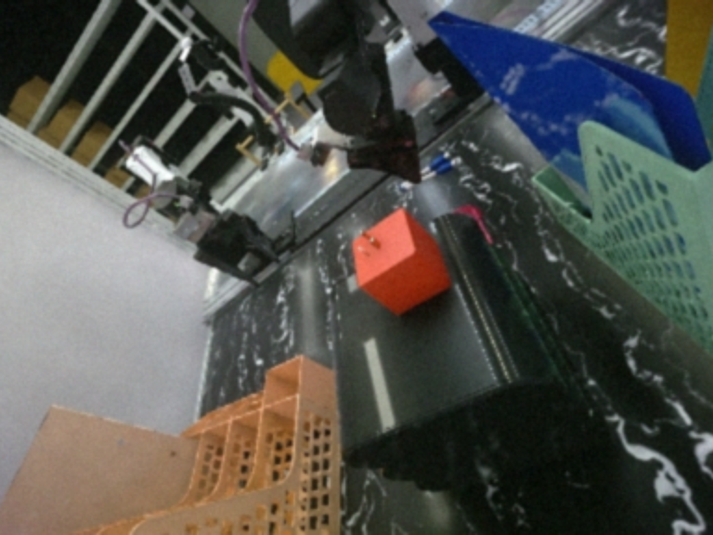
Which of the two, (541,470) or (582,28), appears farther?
(582,28)

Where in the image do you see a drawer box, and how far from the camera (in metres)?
(457, 368), 0.304 metres

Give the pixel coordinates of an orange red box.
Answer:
[418, 274]

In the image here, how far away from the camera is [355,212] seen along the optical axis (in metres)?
0.871

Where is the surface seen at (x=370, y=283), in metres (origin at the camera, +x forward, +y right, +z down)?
(0.335, 0.011, 0.013)

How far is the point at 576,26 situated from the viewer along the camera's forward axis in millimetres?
714

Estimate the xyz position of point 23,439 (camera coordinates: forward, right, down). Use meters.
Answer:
(0.671, -0.610, 0.313)

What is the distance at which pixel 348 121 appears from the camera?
45.0 centimetres

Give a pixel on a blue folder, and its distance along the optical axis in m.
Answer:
[535,73], 0.263 m

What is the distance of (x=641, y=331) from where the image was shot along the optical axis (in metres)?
0.409

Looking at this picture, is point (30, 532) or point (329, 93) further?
point (30, 532)

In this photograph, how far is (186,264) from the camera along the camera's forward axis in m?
1.244

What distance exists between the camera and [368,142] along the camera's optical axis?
542 mm

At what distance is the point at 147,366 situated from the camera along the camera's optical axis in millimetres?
941

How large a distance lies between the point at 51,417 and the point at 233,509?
0.353m

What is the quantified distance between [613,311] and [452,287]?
0.210 m

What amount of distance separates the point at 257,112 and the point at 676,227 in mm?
1313

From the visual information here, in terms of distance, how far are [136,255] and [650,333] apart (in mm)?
1172

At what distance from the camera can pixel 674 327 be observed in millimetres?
393

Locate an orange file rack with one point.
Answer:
(292, 389)

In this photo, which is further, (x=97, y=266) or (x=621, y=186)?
(x=97, y=266)
